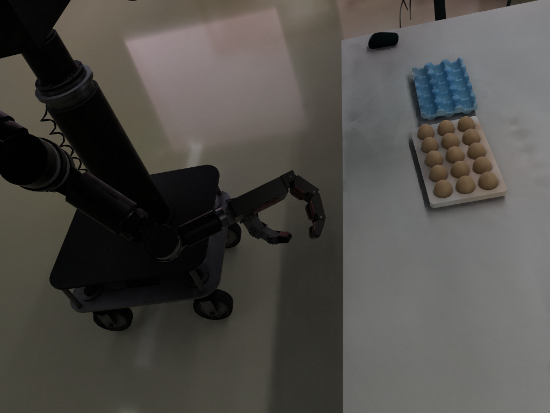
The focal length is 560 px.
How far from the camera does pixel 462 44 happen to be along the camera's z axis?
173.5 centimetres

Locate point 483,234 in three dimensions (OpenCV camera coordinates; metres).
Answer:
(0.456, 0.061, 1.220)

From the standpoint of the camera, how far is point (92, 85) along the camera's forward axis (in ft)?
5.431

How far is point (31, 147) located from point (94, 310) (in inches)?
44.37

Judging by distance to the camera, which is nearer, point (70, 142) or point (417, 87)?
point (417, 87)

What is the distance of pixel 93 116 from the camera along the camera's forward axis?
165.8cm

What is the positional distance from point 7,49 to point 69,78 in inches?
8.02

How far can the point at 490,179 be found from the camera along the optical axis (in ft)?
4.116

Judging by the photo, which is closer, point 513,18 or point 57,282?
point 513,18

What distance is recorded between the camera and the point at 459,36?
177.0 centimetres

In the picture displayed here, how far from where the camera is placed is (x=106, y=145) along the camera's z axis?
172.6 centimetres

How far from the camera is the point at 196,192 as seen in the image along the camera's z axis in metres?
2.103

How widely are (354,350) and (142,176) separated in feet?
3.448

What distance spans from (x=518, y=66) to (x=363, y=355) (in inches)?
39.11

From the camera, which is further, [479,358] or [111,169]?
[111,169]

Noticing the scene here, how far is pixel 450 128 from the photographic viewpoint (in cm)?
141.6

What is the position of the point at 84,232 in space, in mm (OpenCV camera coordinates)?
(-723, 97, 2116)
